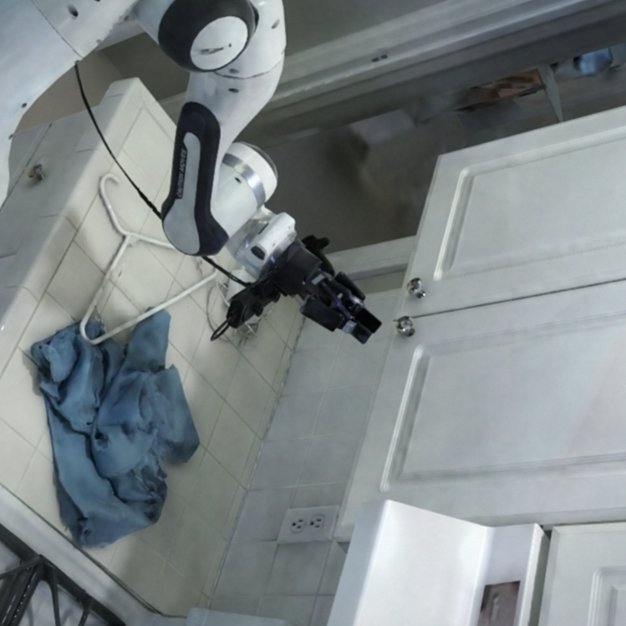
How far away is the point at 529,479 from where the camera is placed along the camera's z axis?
4.561 ft

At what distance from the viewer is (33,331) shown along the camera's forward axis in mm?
1729

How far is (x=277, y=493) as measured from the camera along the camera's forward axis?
205.6 centimetres

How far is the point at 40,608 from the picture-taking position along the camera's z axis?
5.571 feet

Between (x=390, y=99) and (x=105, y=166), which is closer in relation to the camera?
(x=105, y=166)

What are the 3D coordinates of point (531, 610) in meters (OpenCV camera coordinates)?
(0.248, 0.336, 1.274)

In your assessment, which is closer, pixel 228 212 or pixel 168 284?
pixel 228 212

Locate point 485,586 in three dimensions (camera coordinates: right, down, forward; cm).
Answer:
(19.9, 31.6, 130.3)

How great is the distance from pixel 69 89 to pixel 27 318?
164.0cm

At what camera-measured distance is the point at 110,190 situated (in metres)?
1.925

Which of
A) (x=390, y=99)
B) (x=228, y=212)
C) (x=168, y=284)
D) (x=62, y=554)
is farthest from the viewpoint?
(x=390, y=99)

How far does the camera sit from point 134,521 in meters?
1.770

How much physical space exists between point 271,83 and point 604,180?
0.575 m

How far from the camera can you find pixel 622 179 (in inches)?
65.22

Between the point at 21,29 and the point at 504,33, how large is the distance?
190.0 centimetres

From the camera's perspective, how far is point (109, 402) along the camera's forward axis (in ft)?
5.914

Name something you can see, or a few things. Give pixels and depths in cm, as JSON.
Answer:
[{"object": "blue cloth", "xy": [143, 410], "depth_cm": 180.6}, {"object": "white clothing hanger", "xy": [129, 237], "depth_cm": 192.5}]

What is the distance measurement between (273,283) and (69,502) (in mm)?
456
